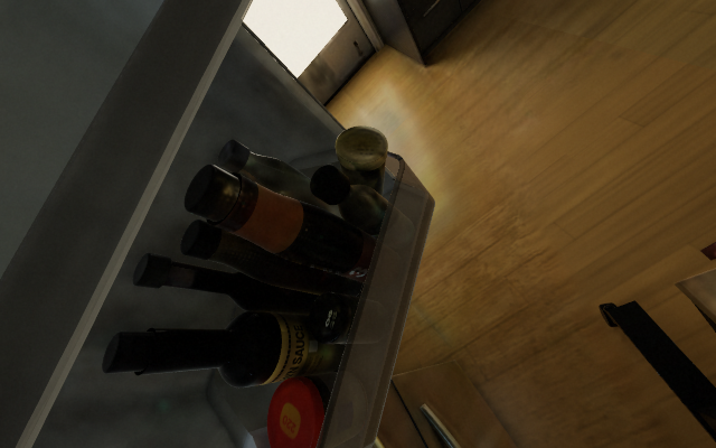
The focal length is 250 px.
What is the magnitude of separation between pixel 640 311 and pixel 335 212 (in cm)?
94.0

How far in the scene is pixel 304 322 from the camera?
0.28 metres

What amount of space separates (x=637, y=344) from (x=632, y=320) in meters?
0.06

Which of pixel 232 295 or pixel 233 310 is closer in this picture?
pixel 232 295

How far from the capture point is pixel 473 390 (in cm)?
92.6

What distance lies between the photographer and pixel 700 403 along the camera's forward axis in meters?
0.61

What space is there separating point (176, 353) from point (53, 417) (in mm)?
144

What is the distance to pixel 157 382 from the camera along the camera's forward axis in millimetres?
270

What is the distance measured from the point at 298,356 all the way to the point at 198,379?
0.501 ft

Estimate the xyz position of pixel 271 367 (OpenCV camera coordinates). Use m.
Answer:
(-0.077, 0.128, 0.226)

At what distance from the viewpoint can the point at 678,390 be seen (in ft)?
2.08

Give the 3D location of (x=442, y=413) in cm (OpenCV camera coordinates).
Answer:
(21.3, 47.8, 63.9)

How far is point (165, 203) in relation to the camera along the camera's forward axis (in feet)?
0.88

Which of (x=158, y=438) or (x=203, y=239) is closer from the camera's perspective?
(x=203, y=239)

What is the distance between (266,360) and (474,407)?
35.10 inches

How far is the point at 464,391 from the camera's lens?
2.806 feet

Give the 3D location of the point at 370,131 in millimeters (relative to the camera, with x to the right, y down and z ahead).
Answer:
(13, -93, 257)

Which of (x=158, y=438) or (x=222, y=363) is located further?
(x=158, y=438)

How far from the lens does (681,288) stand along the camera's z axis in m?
0.33

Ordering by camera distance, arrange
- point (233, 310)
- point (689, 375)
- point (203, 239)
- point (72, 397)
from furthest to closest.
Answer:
1. point (689, 375)
2. point (233, 310)
3. point (72, 397)
4. point (203, 239)

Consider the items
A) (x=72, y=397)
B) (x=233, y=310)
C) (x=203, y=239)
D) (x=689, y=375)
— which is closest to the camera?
(x=203, y=239)

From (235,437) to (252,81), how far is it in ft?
1.17

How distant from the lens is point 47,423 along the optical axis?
20.7 centimetres
